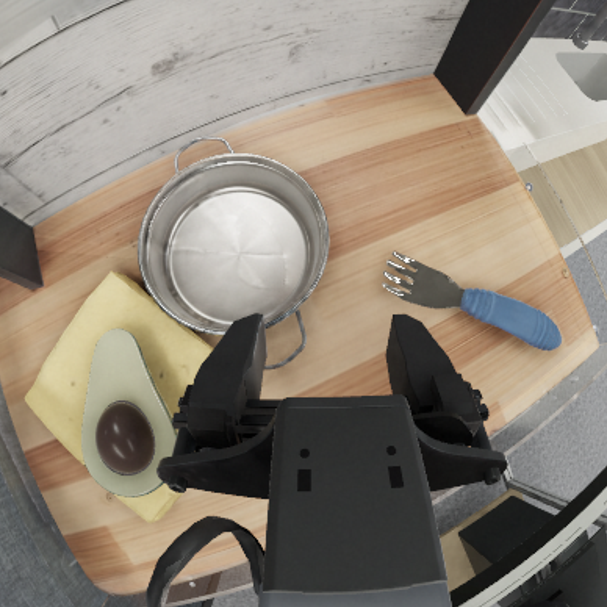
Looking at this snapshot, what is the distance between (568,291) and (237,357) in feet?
0.774

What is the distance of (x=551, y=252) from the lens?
0.218 metres

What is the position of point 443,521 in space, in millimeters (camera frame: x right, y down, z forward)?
(339, 538, 735)

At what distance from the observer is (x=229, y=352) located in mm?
117

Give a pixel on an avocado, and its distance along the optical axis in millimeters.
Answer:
(138, 409), 158 millimeters

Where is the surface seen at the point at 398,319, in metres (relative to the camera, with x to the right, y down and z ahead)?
(0.036, 0.006, 0.136)

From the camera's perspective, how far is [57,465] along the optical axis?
0.176m

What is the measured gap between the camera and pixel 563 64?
0.296m

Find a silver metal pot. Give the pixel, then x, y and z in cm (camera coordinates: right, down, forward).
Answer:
(227, 208), at (-4.5, -5.6, 20.8)

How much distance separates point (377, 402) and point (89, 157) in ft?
0.677

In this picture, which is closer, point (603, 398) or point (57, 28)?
point (57, 28)

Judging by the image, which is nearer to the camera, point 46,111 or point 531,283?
point 46,111

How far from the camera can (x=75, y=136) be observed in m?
0.157

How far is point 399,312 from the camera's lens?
20.5 cm

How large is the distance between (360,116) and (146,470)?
9.83 inches

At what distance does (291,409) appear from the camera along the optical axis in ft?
0.234

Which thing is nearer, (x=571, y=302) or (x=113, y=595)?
(x=113, y=595)

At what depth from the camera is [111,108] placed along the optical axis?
154 millimetres

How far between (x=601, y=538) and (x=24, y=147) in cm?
47.0

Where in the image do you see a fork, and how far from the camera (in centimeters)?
(504, 313), 19.1 centimeters
